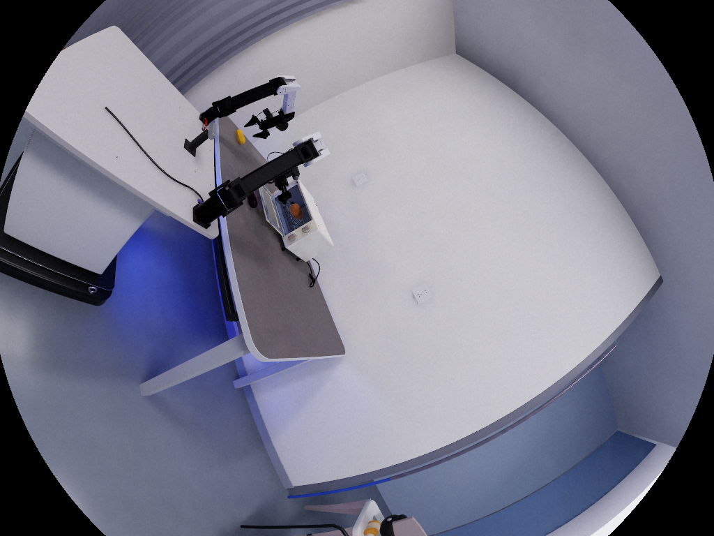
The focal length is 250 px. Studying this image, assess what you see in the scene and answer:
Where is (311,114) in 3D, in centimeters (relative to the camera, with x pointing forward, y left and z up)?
(198.7, 41.6, 140.0)

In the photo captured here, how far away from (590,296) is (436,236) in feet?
3.345

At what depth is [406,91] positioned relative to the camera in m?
1.790

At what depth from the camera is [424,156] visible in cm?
153.8

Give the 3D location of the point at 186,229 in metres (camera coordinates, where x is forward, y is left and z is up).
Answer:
(1.558, 1.255, 0.280)

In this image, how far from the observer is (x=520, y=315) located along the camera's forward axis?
3.663ft

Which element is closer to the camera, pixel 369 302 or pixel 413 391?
pixel 413 391

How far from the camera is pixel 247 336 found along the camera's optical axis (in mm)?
613

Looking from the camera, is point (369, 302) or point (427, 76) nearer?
point (369, 302)

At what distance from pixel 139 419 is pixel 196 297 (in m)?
0.883

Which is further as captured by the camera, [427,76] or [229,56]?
[427,76]

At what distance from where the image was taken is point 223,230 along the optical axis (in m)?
0.748

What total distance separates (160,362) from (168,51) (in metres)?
1.982

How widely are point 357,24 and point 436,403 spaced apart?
8.884 feet

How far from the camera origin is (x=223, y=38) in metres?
1.071

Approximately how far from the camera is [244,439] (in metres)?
1.125

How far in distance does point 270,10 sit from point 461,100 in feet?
5.322

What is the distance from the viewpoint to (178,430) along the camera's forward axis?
0.784 meters

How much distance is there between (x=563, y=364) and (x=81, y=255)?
2203 millimetres

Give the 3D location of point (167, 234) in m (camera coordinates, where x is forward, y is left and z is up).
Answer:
(1.339, 1.253, 0.224)

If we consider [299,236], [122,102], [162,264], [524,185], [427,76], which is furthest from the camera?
[427,76]

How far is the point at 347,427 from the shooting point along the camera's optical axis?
118.2 cm

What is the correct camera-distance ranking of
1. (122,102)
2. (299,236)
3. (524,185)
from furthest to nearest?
(524,185)
(299,236)
(122,102)
